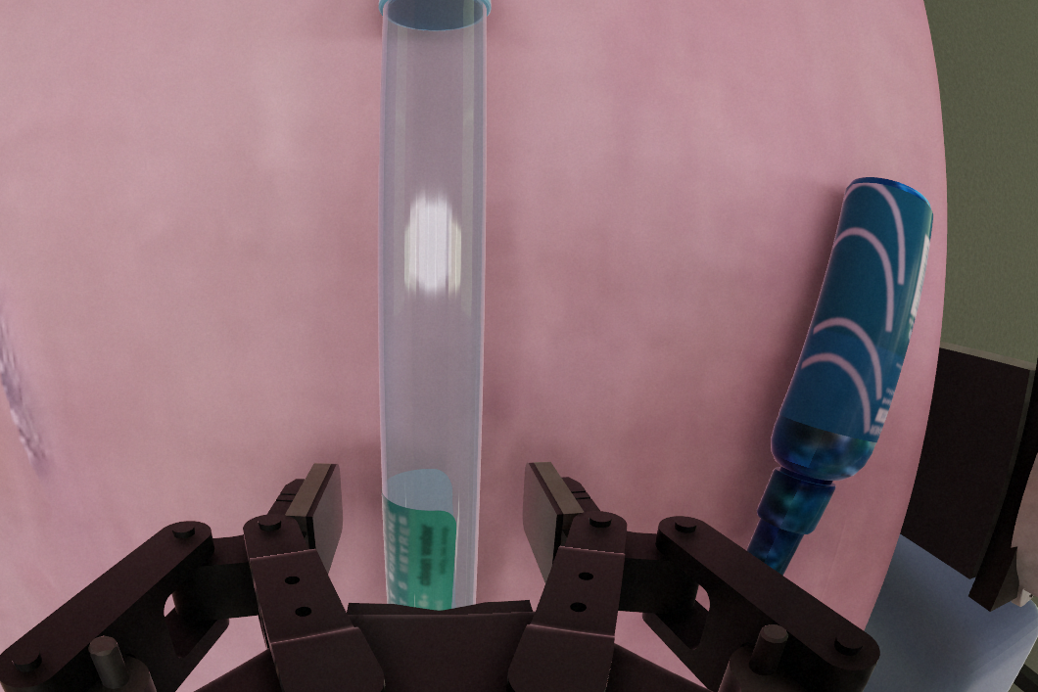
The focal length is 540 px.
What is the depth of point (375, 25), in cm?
14.5
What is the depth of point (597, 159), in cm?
15.6
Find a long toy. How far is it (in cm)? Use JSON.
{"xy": [414, 205], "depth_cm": 12.4}
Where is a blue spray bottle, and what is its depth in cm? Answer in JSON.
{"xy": [854, 332], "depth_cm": 13.9}
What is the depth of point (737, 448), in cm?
17.7
